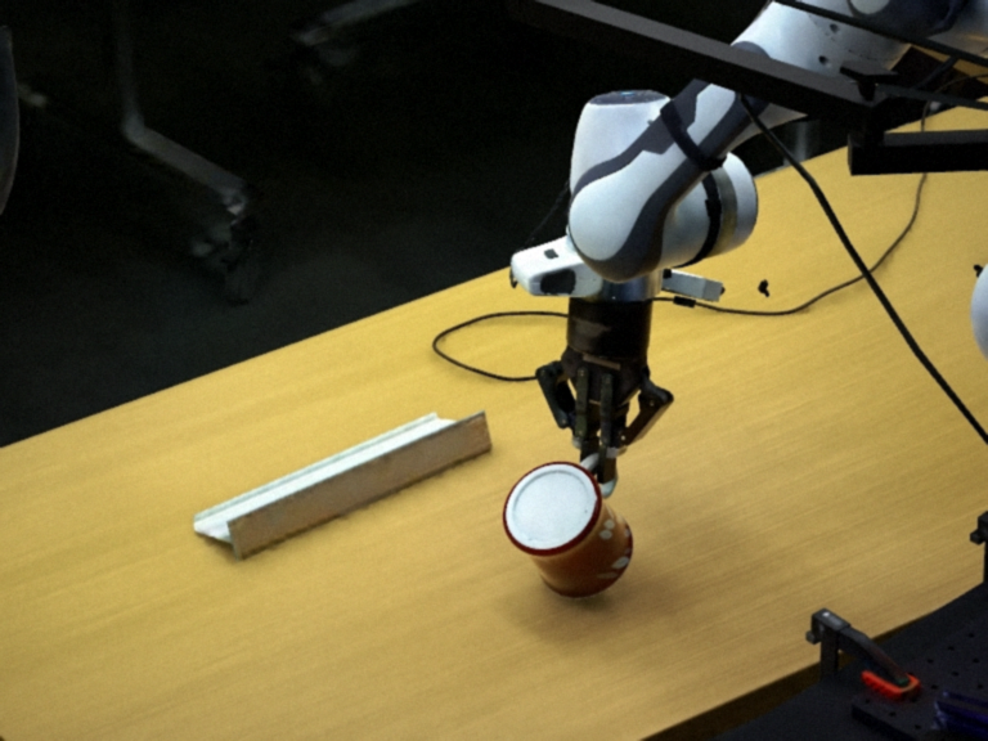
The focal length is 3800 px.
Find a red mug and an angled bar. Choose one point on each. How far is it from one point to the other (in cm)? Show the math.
Red mug: at (551, 525), depth ≈ 334.8 cm
Angled bar: at (373, 476), depth ≈ 355.9 cm
Offset in the image plane ≈ 16.7 cm
Depth offset = 355.9 - 334.8 = 21.1 cm
Straight-line distance = √(offset in the image plane² + depth offset²) = √(16.7² + 21.1²) = 26.9 cm
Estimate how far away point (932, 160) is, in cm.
230.6
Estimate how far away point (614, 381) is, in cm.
336.8
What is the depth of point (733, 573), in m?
3.44
